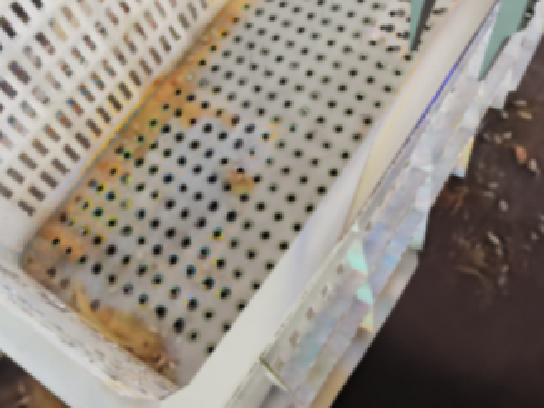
| the point at <413, 100> vs the point at <168, 277> nearer | the point at <413, 100> |
| distance from camera to the point at <100, 40> | 62.7 cm |
| the point at <160, 239> observed depth | 64.6 cm |
| estimated depth of the point at <330, 238> | 33.2 cm |
| the point at <330, 146> / the point at <413, 100> distance | 29.7 cm |
| direct distance the point at <168, 277>–the point at <160, 239> | 3.9 cm |
